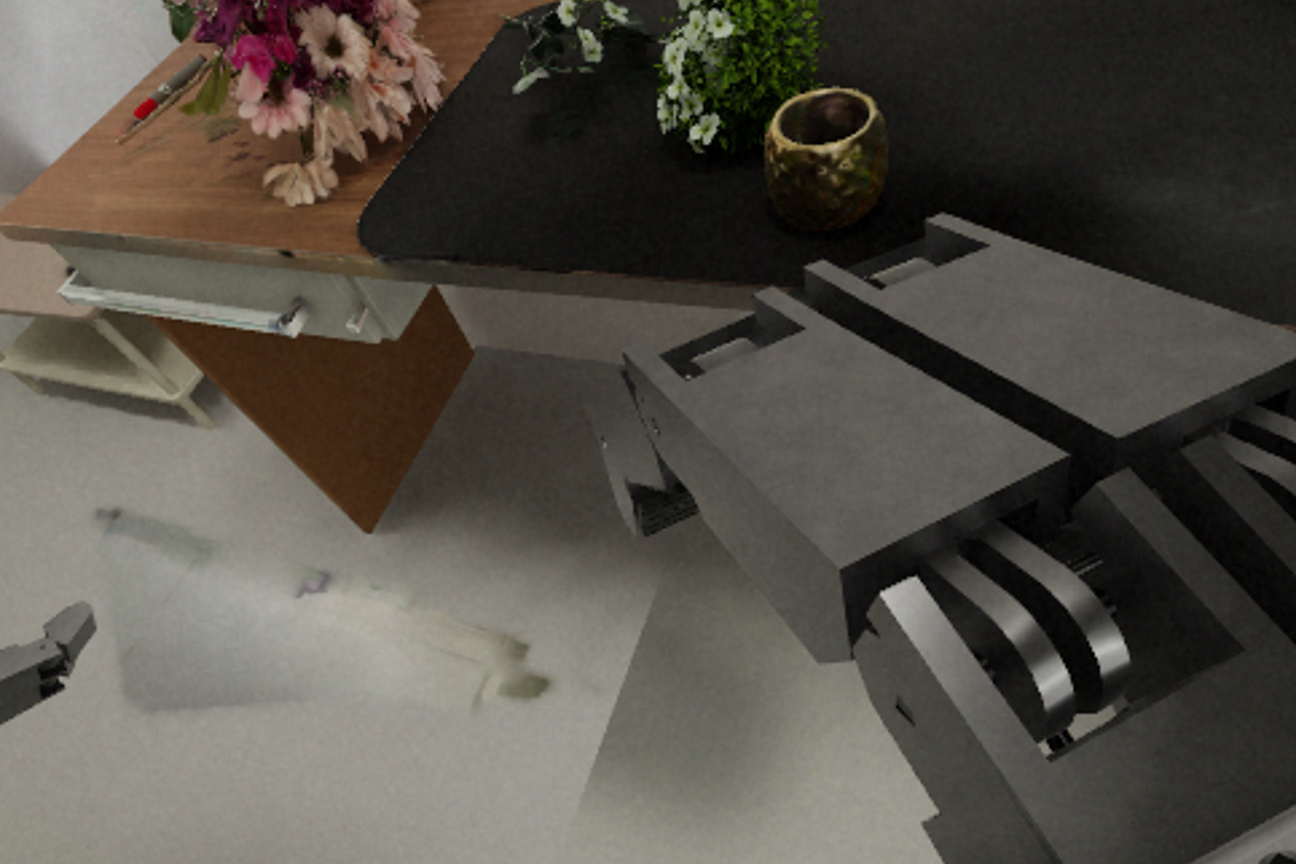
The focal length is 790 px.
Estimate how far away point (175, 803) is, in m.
1.219
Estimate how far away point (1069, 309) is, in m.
0.092
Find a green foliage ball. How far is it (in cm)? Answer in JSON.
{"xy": [741, 92], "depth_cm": 54.6}
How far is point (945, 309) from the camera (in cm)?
9.9
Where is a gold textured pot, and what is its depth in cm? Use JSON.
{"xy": [846, 178], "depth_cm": 47.6}
